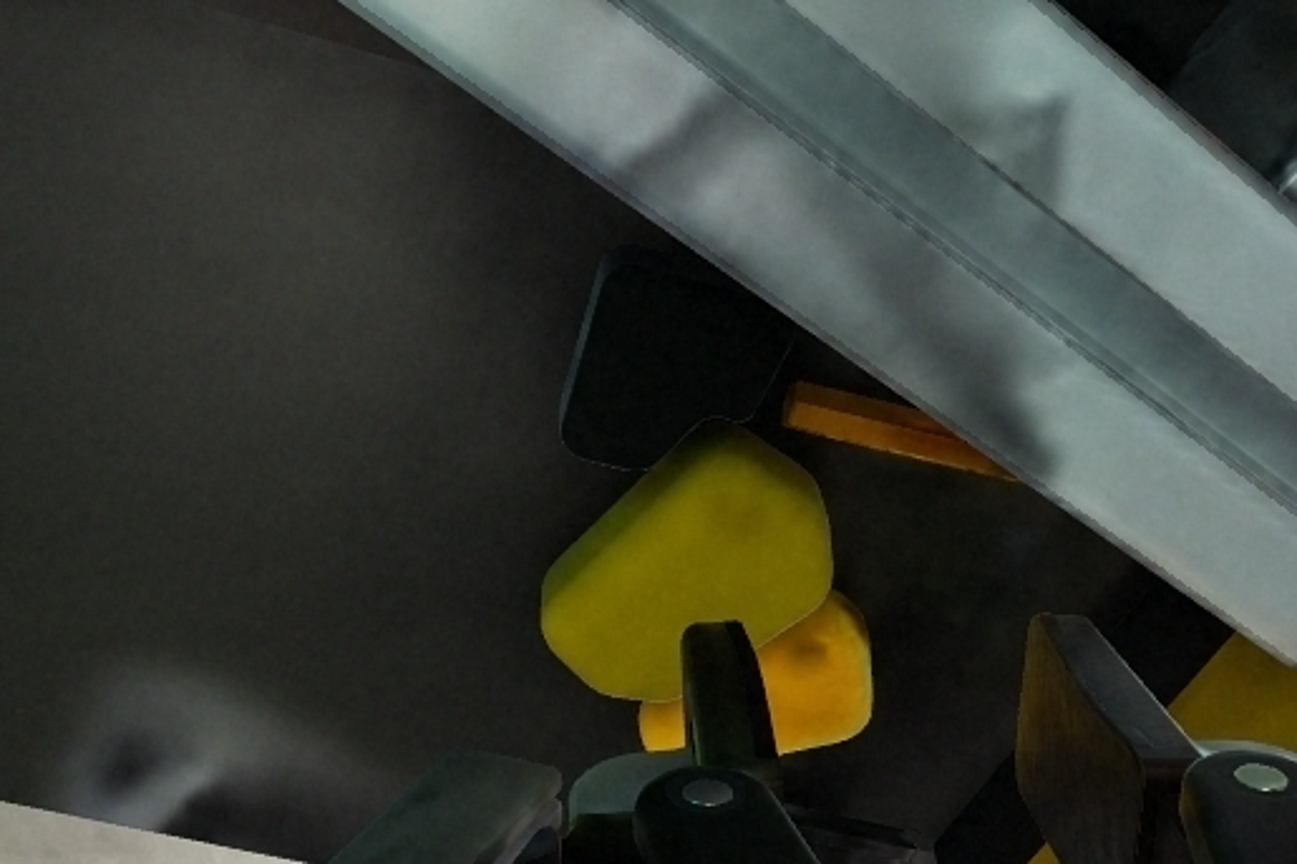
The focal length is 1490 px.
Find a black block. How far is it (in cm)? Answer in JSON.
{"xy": [701, 366], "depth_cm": 19.6}
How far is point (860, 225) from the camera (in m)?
0.15
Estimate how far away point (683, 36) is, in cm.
15.0
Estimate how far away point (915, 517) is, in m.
0.22
